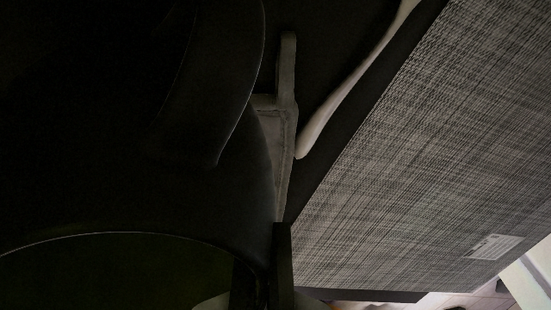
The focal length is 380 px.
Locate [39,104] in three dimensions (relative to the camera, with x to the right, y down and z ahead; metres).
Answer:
(-0.063, -0.013, 0.100)

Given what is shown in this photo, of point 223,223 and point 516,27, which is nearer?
point 223,223

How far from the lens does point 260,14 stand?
0.308ft

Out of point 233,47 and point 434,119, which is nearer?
point 233,47

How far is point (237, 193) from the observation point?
10.4 centimetres

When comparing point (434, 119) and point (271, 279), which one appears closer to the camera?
point (271, 279)

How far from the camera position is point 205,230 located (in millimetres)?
90

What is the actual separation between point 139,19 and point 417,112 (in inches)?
7.49

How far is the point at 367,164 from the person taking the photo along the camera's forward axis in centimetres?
29.3

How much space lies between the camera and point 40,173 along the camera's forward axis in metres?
0.086

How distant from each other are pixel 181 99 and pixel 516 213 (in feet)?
1.363

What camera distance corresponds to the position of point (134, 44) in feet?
0.406

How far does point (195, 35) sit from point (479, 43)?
217 mm

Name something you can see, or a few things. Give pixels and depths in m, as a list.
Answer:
- silver fork (300, 143): 0.256 m

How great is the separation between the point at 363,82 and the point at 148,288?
0.561ft

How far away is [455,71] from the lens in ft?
0.816

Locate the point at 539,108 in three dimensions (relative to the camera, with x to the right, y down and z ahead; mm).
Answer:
(204, -36, 291)

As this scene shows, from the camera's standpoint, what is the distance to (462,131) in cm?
29.0
